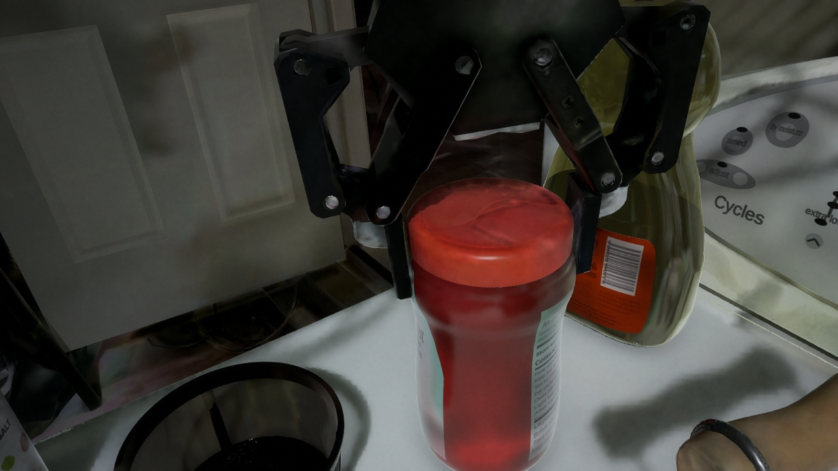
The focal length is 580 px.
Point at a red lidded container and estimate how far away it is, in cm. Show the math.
Location: (490, 386)
Endpoints: (415, 363), (561, 357)
Size in the image = √((561 − 415)² + (363 − 357)²) = 146 px
Actual size ≈ 6.3 cm
Distance = focal length × actual size / size in the image = 580 × 6.3 / 146 = 25.0 cm
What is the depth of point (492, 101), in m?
0.193
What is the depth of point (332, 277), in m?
1.711
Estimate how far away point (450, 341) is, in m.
0.226
